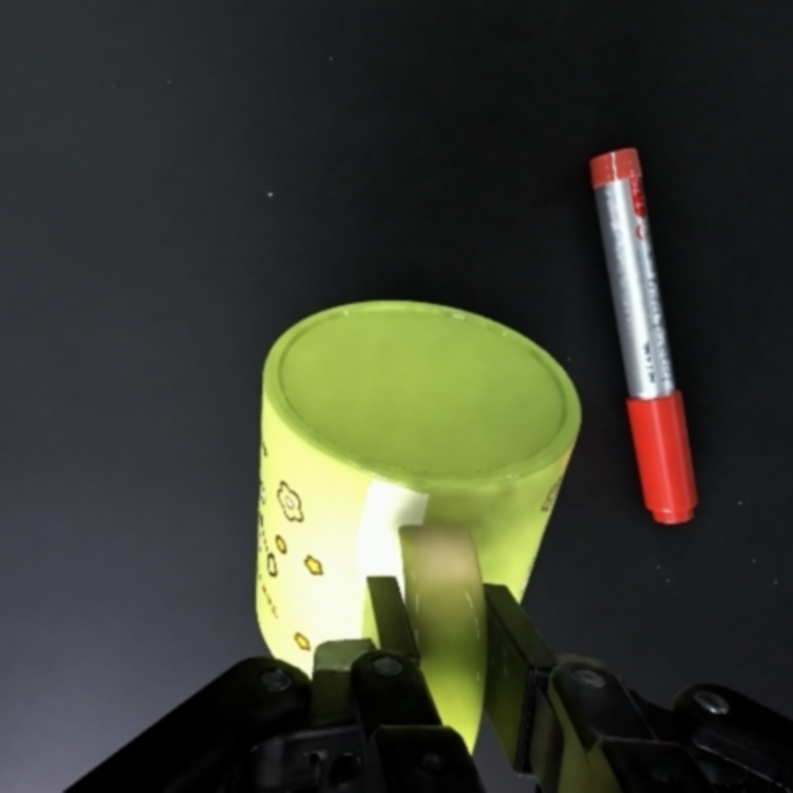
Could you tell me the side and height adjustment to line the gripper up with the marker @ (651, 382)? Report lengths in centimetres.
About 10 cm right and 4 cm up.
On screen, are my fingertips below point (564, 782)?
No.
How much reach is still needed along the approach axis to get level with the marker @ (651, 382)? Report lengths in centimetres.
10 cm forward.
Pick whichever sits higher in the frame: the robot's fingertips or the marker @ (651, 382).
The marker @ (651, 382) is higher in the frame.
